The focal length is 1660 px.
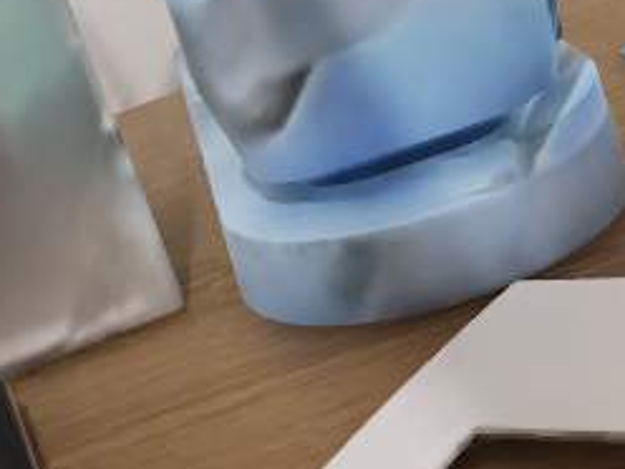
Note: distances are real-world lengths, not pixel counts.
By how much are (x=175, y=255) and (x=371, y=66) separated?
8.7cm

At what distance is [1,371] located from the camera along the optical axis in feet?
1.084

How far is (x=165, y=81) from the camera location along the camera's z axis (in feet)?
1.717

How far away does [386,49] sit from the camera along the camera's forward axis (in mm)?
302

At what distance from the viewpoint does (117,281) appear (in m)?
0.332

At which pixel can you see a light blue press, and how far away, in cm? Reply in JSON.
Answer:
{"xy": [376, 64], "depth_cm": 30.3}

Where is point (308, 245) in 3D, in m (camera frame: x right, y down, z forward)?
(-0.001, 0.002, 0.302)

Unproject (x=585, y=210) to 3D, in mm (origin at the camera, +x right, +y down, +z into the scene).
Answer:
(50, -4, 305)

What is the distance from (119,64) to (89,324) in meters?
0.200

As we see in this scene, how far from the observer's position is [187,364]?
1.024ft

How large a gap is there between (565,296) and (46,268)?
108mm

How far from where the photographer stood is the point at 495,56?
0.307m

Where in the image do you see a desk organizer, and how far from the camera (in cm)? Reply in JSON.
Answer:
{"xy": [18, 190], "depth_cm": 32.2}

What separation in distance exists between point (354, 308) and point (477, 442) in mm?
59

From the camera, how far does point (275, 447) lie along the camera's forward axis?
0.269m

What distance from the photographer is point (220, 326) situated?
1.064 ft
